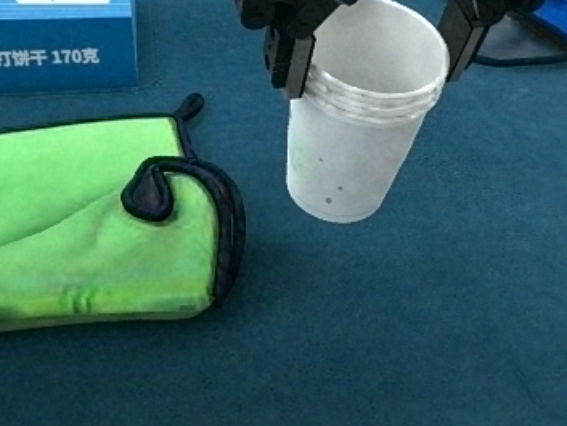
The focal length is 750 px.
Estimate how far from the lens the spot at pixel x=289, y=21 is.
=> Close to 27.8 cm.
Work out whether the paper cup at pixel x=328, y=169 or the blue cookie box at pixel x=45, y=5 is the more distant one.
=> The more distant is the blue cookie box.
What depth would a depth sensor at the camera report for the spot at pixel x=318, y=166?
=> The spot at pixel x=318, y=166 sits about 34.9 cm away.
